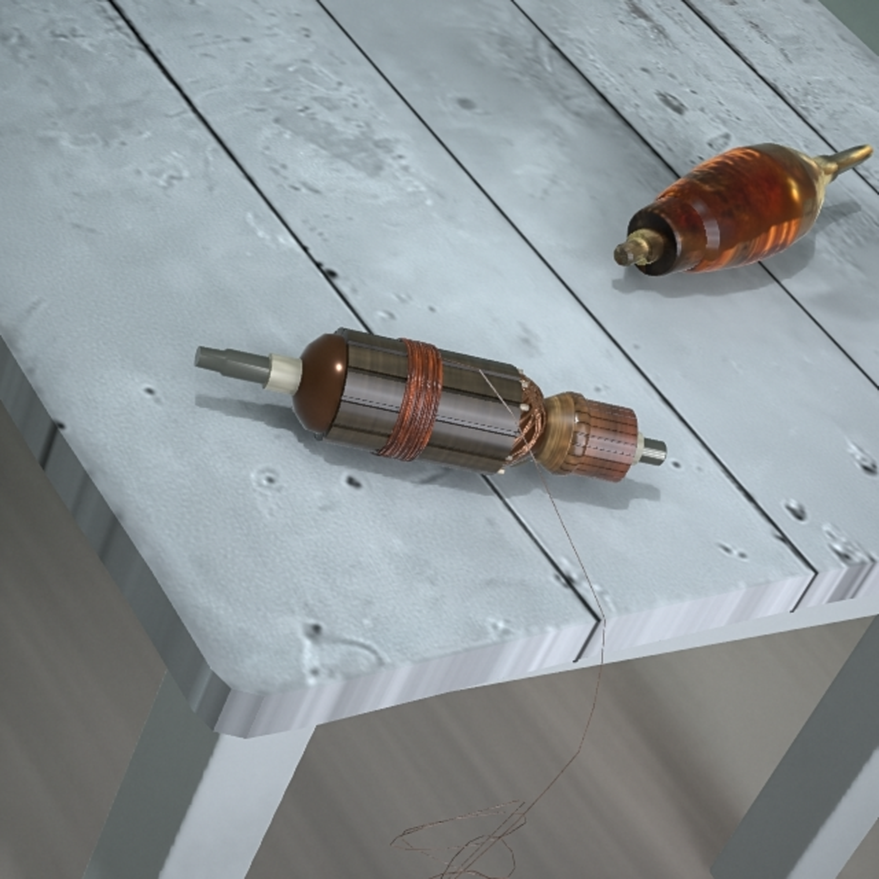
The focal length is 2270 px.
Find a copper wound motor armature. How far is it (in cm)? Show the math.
Position in the image: (449, 423)
Opposite edges: (195, 355), (665, 455)
Apparent span = √((665 − 195)² + (455 − 355)²) = 481 px
True span ≈ 14.4 cm
Depth = focal length × true span / apparent span = 2270 × 14.4 / 481 = 68.0 cm
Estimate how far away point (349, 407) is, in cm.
63.4
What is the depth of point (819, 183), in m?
0.82
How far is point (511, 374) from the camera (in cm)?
65.4
